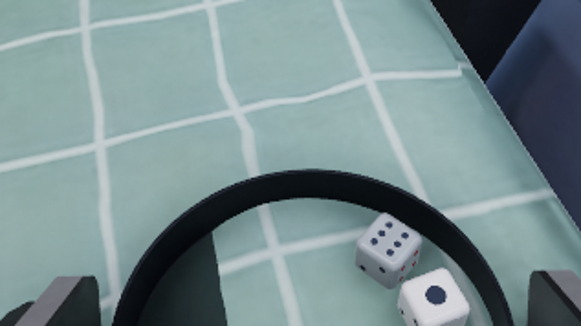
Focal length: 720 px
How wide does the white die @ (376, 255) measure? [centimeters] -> 1.4 cm
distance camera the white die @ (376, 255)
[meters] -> 0.159 m
